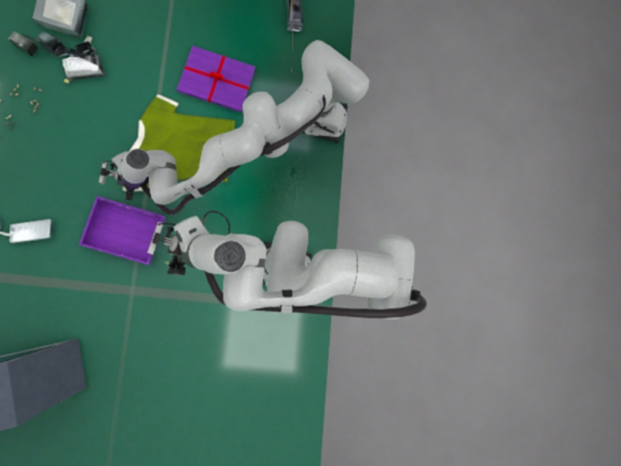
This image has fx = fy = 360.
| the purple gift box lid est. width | 0.9 ft. |
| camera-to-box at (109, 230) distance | 4.8 ft. |
